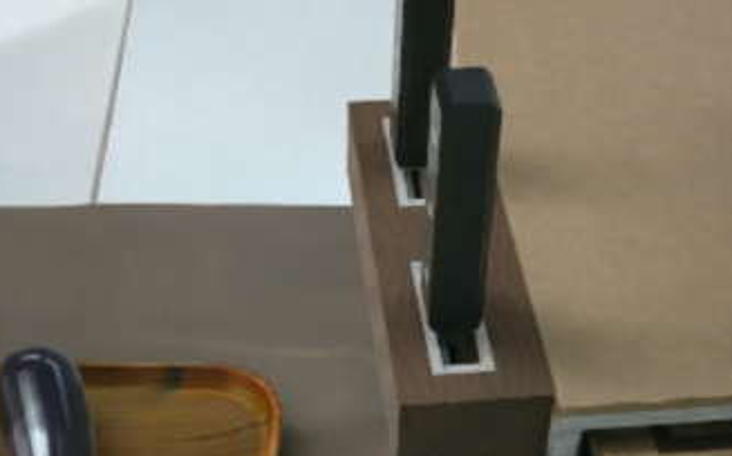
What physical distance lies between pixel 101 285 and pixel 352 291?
13.6 cm

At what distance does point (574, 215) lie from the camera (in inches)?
18.11

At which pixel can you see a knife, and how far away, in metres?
(453, 148), 0.372 metres

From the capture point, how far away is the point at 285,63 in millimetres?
948

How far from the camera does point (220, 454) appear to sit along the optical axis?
685 mm

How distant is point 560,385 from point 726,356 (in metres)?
0.05

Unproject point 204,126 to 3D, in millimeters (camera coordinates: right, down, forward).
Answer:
(-100, -63, 893)

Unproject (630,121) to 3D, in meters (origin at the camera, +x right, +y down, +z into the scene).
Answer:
(0.092, -0.037, 0.499)

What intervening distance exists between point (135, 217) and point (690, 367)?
1.535 feet

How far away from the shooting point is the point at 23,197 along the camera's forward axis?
842 mm

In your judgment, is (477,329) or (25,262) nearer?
(477,329)

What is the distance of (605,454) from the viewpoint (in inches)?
15.93

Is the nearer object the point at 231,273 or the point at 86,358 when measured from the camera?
the point at 86,358

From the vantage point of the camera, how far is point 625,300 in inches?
16.94

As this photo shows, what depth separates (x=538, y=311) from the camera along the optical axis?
0.43 m

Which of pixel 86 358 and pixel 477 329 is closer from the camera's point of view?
pixel 477 329

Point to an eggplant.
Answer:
(54, 445)

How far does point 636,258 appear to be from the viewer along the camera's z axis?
44.5 cm
